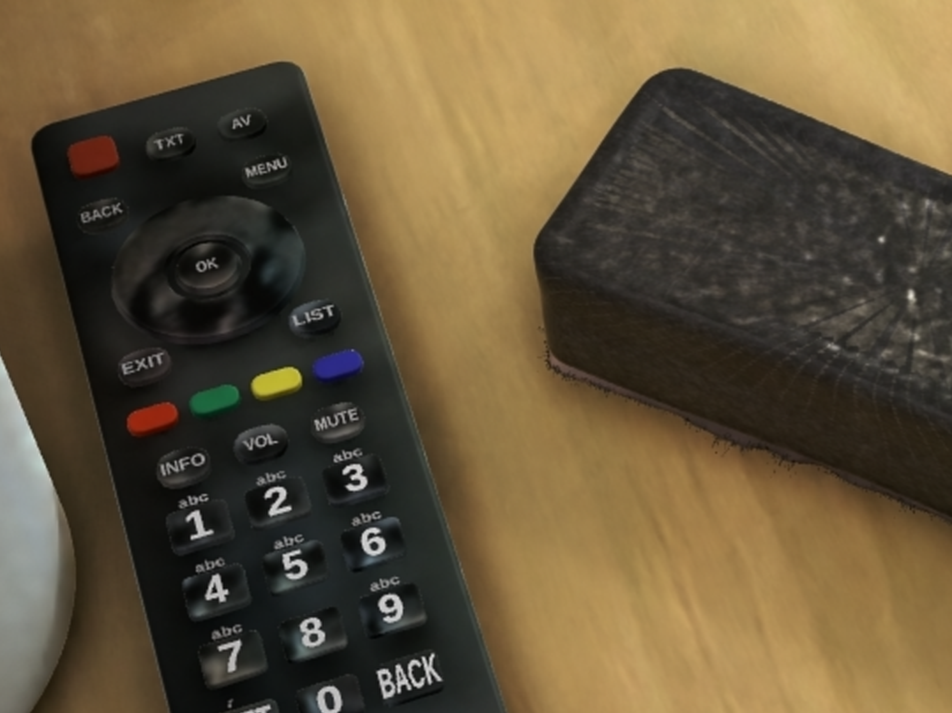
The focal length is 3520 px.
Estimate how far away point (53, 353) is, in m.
0.614
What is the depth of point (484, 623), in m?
0.574
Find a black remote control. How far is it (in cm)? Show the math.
Location: (355, 588)
Opposite edges: (116, 496), (412, 416)
Size in the image = √((412 - 116)² + (496 - 416)²) = 307 px
Actual size ≈ 4.9 cm
Depth = focal length × actual size / size in the image = 3520 × 4.9 / 307 = 56.2 cm
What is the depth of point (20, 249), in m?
0.628
